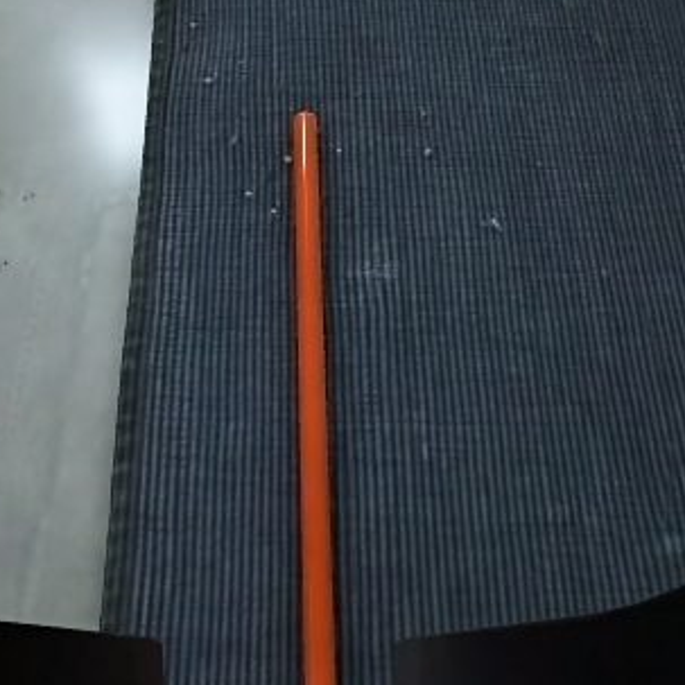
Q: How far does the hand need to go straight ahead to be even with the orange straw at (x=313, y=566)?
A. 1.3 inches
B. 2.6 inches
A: B. 2.6 inches
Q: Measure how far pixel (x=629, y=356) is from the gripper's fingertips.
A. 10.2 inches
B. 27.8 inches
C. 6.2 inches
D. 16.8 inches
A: C. 6.2 inches
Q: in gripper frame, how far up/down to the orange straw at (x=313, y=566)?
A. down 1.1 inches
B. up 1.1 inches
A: A. down 1.1 inches
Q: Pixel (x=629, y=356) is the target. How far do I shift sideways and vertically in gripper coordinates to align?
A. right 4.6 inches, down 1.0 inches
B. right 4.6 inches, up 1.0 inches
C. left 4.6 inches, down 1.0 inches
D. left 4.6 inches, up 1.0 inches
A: B. right 4.6 inches, up 1.0 inches
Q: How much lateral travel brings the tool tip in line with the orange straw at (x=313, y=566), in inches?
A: Right 0.3 inches
